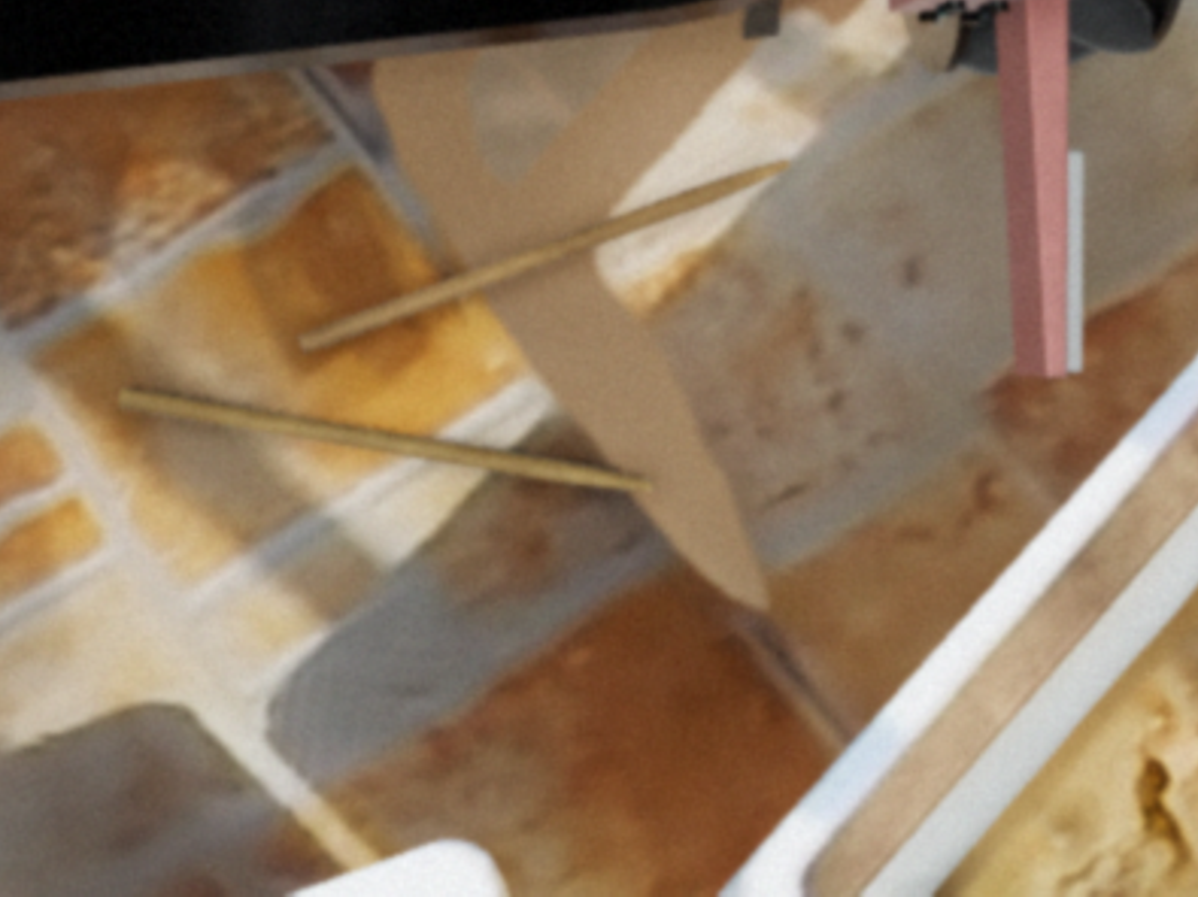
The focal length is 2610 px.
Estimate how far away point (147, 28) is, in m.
0.724
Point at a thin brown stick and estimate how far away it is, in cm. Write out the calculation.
Pixel: (377, 443)
Opposite edges: (118, 397), (651, 486)
Size in the image = √((651 - 118)² + (486 - 397)²) = 540 px
True size ≈ 16.8 cm
Depth = focal length × true size / size in the image = 2610 × 16.8 / 540 = 81.2 cm
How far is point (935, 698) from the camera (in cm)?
56.5
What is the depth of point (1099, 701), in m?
0.646
